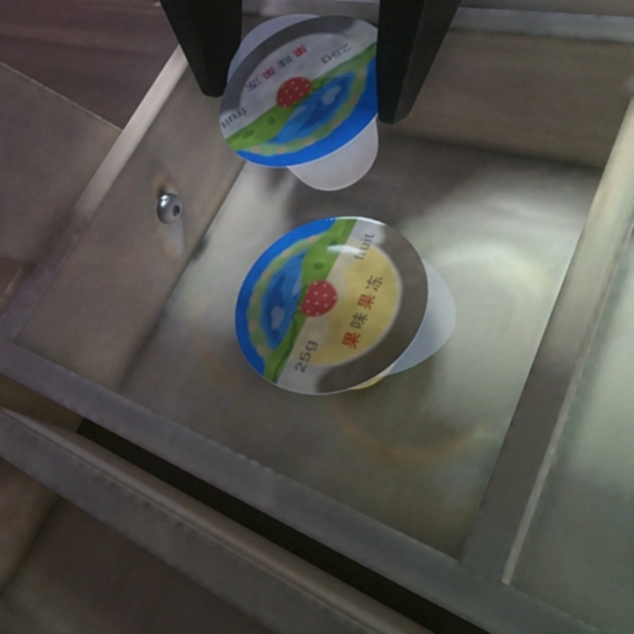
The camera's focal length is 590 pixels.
the small yellow jelly cup at <394, 302> depth	140 mm
true distance the spot at pixel <2, 506> to the white jelly cup at <290, 74>	146 mm
depth to the white jelly cup at <290, 74>	159 mm
nearer to lens (the spot at pixel <2, 506> / the spot at pixel <49, 470>)	The spot at pixel <49, 470>
distance between the spot at pixel <204, 255> and the small yellow jelly cup at <394, 302>	90 mm
